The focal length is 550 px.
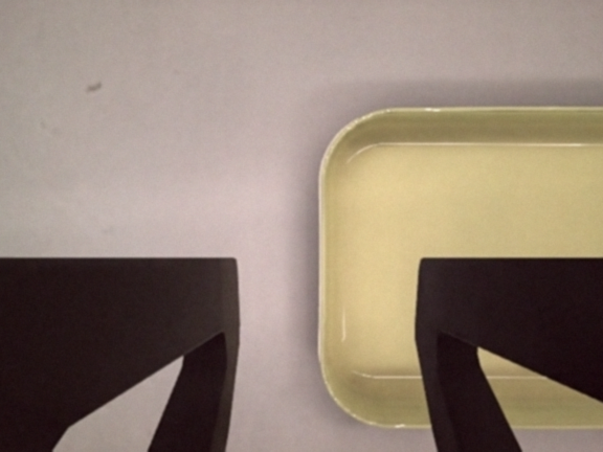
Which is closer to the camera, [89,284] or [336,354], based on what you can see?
[89,284]

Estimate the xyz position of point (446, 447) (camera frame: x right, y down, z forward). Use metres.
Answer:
(0.019, 0.029, 0.071)

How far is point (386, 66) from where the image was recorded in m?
0.156

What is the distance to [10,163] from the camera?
0.524 feet

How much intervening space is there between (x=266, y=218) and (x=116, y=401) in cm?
7.2

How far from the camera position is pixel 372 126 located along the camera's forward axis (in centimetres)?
15.2

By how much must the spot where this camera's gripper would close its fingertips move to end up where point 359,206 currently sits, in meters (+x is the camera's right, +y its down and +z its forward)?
(0.012, -0.017, 0.068)

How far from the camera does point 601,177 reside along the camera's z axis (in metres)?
0.157

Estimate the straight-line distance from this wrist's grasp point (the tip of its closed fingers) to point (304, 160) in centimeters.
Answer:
7.5

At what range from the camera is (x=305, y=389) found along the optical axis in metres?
0.166

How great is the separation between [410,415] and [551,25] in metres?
0.116

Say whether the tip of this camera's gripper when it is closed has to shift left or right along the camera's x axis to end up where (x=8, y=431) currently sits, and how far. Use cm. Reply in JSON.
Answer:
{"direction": "left", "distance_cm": 1.8}

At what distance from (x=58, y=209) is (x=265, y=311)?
0.220 ft

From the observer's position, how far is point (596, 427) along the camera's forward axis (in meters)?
0.145

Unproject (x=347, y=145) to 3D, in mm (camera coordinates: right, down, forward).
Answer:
(13, -22, 154)

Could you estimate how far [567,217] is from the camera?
0.158 metres

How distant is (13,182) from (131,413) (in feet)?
0.251

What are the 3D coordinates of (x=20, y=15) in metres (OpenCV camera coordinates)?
(-0.079, -0.059, 0.155)

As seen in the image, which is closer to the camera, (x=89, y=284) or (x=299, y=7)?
(x=89, y=284)

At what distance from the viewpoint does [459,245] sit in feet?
0.522

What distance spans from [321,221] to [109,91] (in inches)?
2.85

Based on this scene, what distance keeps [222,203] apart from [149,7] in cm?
5.8

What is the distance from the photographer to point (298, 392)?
16.6 centimetres

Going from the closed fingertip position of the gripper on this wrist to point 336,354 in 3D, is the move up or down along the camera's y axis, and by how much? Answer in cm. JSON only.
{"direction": "down", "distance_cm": 2.6}
